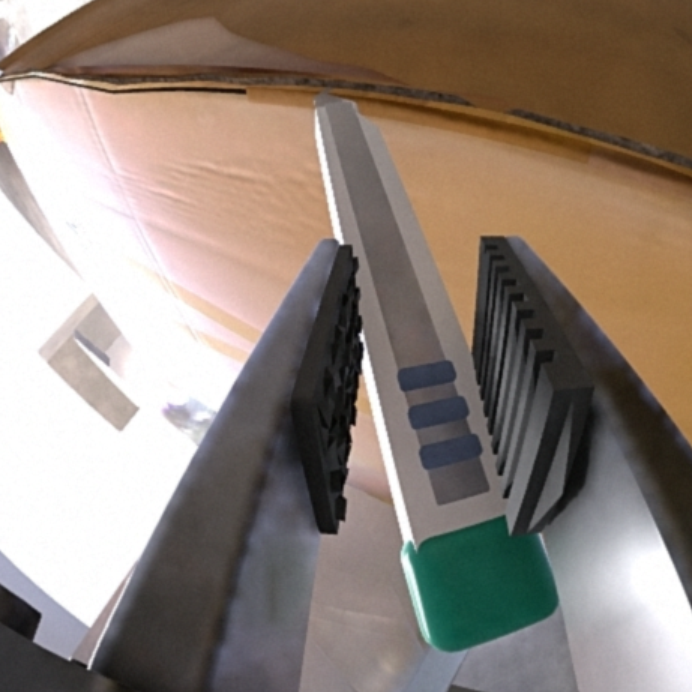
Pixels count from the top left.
Distance, pixel (300, 228) to pixel (601, 526) in cm?
18.9cm
Need depth of pixel (300, 228) from the camera. Answer in cm.
20.0cm
Estimate the real-world distance between pixel (370, 658) and pixel (374, 346). Answer in cm.
74.5cm
camera to pixel (370, 658) distance pls
Answer in cm.
60.4cm
So how far is pixel (365, 568) from pixel (427, 225) in cm?
71.4cm
How far into the scene is pixel (374, 346), counting from the camera in cm?
7.7cm
Which one is closer to the lens, pixel (365, 568) or pixel (586, 12), in this image?
Pixel (586, 12)
